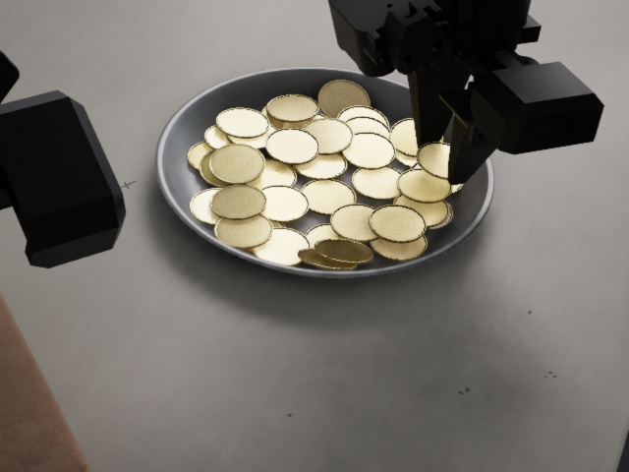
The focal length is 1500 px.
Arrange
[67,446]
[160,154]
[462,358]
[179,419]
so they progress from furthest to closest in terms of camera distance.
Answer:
[160,154] > [462,358] > [179,419] > [67,446]

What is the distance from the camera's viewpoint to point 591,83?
1.004m

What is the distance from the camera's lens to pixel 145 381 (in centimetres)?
76.6

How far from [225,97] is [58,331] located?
0.219 metres

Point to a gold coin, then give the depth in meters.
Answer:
(231, 208), 0.863 meters

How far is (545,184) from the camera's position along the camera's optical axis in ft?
3.006

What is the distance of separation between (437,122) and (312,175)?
81mm

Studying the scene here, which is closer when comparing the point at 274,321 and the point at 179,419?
the point at 179,419

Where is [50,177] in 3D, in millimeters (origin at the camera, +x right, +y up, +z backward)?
(-95, 21, -541)

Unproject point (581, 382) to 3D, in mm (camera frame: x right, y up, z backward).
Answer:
(140, -77, -789)

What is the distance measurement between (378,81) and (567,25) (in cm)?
17.8

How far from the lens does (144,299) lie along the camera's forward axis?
2.664 ft

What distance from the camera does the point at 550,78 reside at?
78.8 cm

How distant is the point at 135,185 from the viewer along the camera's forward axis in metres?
0.886

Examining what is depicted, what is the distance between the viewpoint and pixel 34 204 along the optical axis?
1.755 ft

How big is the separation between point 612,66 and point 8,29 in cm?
40.9

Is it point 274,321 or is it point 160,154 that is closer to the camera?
point 274,321

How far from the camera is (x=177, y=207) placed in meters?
0.844
